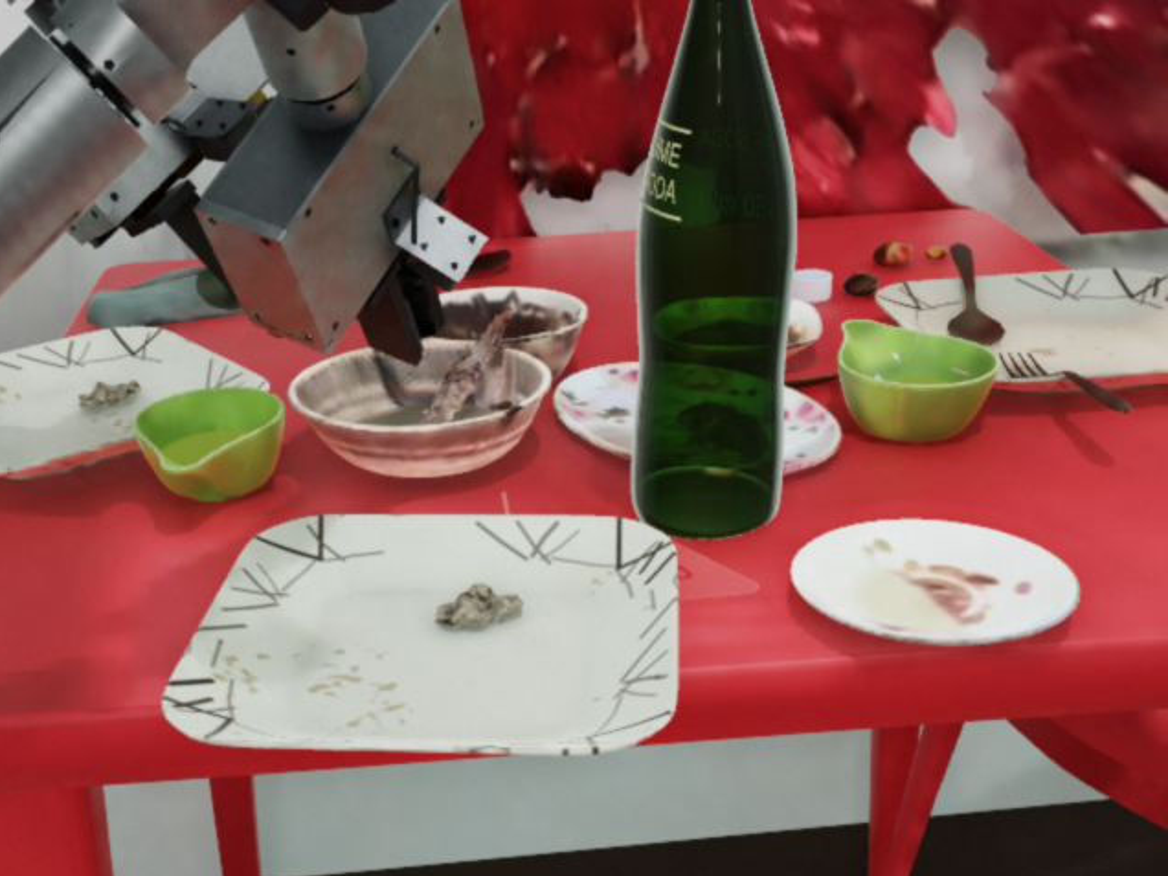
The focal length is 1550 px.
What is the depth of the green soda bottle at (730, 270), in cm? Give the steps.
Actual size ≈ 7.5 cm
Opposite edges: (637, 266), (794, 273)
Apparent size = √((794 − 637)² + (273 − 266)²) = 157 px
Distance = focal length × actual size ÷ apparent size = 1550 × 7.5 ÷ 157 = 74.0 cm
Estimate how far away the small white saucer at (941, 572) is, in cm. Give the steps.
Actual size ≈ 12.6 cm
Opposite edges: (793, 583), (1078, 583)
Apparent size = 1078 − 793 = 285 px
Distance = focal length × actual size ÷ apparent size = 1550 × 12.6 ÷ 285 = 68.5 cm
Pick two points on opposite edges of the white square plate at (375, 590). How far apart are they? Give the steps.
Actual size ≈ 21.0 cm
Opposite edges: (194, 634), (677, 634)
Apparent size = 677 − 194 = 483 px
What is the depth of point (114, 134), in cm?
49.7
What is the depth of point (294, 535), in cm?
77.0
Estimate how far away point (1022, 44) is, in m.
1.33
